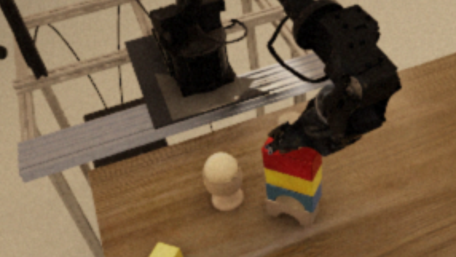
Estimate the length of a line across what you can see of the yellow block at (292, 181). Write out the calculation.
Real size ≈ 6.5 cm
Edge pixels: (266, 182), (320, 181)
Size in the image = √((320 − 266)² + (182 − 181)²) = 54 px
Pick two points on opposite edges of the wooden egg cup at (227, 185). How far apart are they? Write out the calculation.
Real size ≈ 4.3 cm
Edge pixels: (209, 191), (242, 181)
Size in the image = √((242 − 209)² + (191 − 181)²) = 34 px
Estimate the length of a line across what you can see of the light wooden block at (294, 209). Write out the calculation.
Real size ≈ 6.4 cm
Edge pixels: (266, 203), (315, 215)
Size in the image = √((315 − 266)² + (215 − 203)²) = 50 px
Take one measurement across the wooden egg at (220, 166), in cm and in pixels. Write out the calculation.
Real size ≈ 4.0 cm
Edge pixels: (204, 166), (237, 166)
Size in the image = 237 − 204 = 33 px
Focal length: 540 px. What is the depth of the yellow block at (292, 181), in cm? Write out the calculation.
Distance = focal length × real size ÷ size in the image = 540 × 6.5 ÷ 54 = 65.0 cm
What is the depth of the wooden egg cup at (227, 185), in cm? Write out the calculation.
Distance = focal length × real size ÷ size in the image = 540 × 4.3 ÷ 34 = 68.3 cm
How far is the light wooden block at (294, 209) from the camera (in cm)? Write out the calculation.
Distance = focal length × real size ÷ size in the image = 540 × 6.4 ÷ 50 = 69.1 cm
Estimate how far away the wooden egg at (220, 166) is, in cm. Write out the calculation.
Distance = focal length × real size ÷ size in the image = 540 × 4.0 ÷ 33 = 65.5 cm
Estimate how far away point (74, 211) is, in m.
1.034
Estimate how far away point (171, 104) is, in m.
0.831
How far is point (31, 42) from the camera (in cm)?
87.0
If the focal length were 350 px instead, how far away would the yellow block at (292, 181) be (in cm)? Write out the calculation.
Distance = focal length × real size ÷ size in the image = 350 × 6.5 ÷ 54 = 42.1 cm
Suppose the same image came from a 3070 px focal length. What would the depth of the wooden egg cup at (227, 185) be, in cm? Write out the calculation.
Distance = focal length × real size ÷ size in the image = 3070 × 4.3 ÷ 34 = 388.3 cm
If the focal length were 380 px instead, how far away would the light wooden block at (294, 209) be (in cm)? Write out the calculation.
Distance = focal length × real size ÷ size in the image = 380 × 6.4 ÷ 50 = 48.6 cm
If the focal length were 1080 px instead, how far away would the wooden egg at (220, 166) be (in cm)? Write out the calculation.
Distance = focal length × real size ÷ size in the image = 1080 × 4.0 ÷ 33 = 130.9 cm
